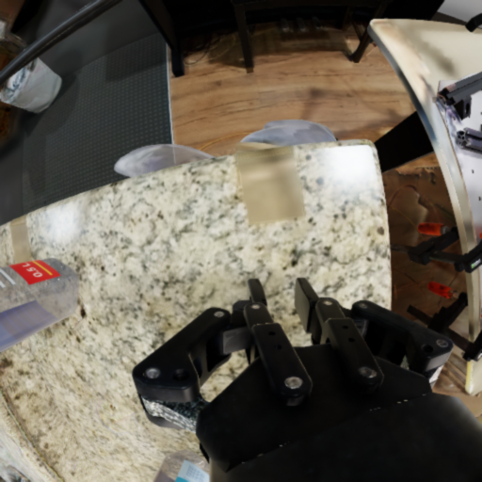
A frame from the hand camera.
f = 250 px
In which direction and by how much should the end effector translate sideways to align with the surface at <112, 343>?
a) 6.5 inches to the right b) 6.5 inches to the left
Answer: b
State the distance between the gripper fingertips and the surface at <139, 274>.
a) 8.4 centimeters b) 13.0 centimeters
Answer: b
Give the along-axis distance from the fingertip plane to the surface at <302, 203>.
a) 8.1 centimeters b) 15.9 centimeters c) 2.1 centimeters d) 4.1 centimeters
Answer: d
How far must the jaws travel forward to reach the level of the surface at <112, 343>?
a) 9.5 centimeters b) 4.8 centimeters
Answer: b
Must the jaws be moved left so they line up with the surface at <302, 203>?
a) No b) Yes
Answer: a
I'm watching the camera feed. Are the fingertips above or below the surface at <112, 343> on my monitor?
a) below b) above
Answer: b
